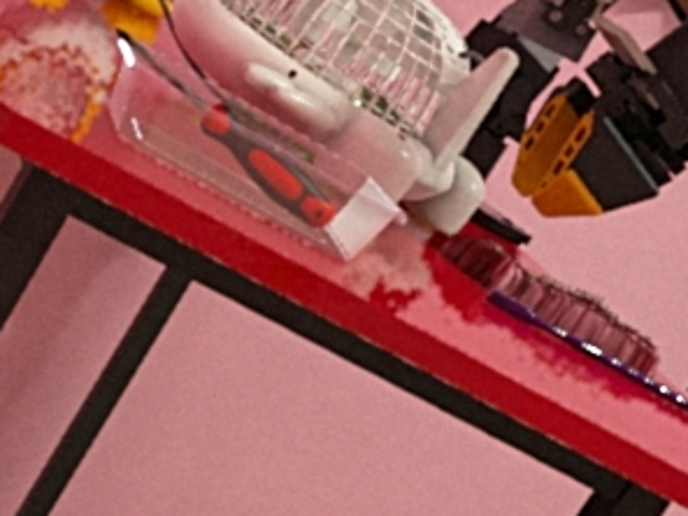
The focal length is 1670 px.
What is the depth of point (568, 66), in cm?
210.9
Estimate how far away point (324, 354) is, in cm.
218.5
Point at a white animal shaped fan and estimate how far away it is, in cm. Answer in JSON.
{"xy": [398, 36], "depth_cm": 122.6}
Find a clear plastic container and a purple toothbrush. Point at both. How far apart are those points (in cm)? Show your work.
Clear plastic container: at (291, 189), depth ≈ 88.6 cm
Purple toothbrush: at (619, 366), depth ≈ 110.2 cm
Gap across the image ≈ 25.8 cm
Depth gap = 110.2 - 88.6 = 21.6 cm
Distance = √(gap across the image² + depth gap²) = √(25.8² + 21.6²) = 33.6 cm
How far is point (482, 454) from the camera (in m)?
2.265
